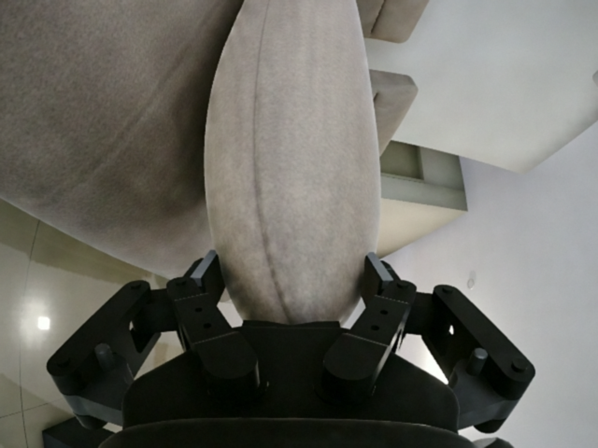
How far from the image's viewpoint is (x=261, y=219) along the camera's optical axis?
0.113 meters

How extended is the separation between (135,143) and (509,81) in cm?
191.5

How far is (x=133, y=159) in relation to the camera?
163 mm

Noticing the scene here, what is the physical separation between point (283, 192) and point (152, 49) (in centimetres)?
12.6

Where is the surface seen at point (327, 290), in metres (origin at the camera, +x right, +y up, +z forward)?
(0.011, -0.026, 0.107)

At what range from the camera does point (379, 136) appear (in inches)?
48.77

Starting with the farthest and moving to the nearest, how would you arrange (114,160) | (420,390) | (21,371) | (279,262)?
(21,371)
(114,160)
(279,262)
(420,390)

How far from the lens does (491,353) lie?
61 mm

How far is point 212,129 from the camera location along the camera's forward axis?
0.484 ft

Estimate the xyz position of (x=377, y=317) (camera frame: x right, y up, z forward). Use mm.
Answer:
(23, -27, 76)

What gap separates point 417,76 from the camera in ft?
4.489

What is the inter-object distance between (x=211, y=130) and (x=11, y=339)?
562 mm

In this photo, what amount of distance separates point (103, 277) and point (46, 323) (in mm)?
251

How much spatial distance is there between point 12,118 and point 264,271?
0.136 m

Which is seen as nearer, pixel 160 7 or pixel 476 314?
pixel 476 314

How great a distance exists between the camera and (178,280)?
102 mm

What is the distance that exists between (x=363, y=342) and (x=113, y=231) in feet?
0.720

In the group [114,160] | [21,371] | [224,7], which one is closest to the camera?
[114,160]

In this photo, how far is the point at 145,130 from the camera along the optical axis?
16.1cm

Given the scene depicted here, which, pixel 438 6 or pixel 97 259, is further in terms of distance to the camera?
pixel 438 6

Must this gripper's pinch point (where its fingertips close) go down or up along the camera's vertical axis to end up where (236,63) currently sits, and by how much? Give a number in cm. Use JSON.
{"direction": "up", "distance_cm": 12.5}

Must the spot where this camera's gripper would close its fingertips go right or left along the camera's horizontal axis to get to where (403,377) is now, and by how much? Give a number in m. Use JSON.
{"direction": "right", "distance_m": 0.030}

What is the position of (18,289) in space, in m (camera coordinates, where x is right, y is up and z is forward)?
(-0.519, -0.122, 0.321)

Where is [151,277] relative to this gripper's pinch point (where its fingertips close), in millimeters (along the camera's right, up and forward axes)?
(-569, -186, 823)

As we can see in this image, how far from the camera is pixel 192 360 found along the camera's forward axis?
64 mm

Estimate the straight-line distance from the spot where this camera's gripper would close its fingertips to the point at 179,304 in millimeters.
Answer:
79

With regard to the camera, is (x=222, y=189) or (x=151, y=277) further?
(x=151, y=277)
